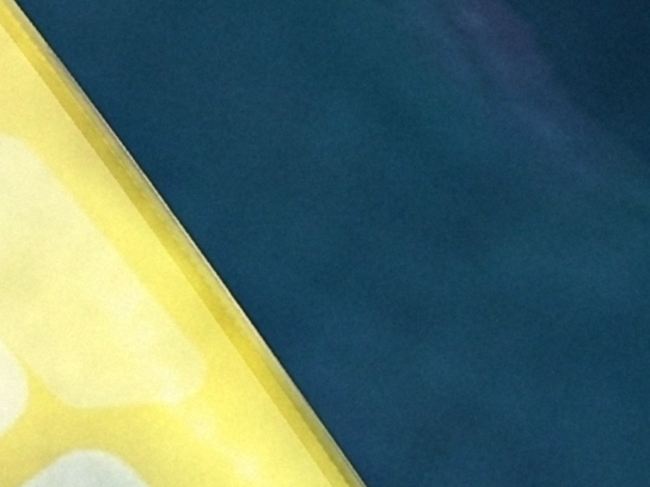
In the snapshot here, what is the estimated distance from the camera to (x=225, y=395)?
0.784 metres

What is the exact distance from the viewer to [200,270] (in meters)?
0.789

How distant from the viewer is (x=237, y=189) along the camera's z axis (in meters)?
0.872

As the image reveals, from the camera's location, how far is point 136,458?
0.780 meters

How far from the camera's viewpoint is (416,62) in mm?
880

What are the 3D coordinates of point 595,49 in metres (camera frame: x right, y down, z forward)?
(0.042, -0.030, 0.883)

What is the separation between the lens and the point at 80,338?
0.784 meters

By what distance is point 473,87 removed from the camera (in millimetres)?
879

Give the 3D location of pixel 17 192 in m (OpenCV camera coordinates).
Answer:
(-0.042, -0.007, 0.789)

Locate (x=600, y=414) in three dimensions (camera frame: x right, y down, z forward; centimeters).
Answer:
(4.2, 2.6, 86.7)

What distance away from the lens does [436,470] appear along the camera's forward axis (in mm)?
862

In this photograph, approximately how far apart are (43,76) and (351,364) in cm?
9.4

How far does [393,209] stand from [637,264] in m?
0.038

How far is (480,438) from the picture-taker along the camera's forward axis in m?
0.864
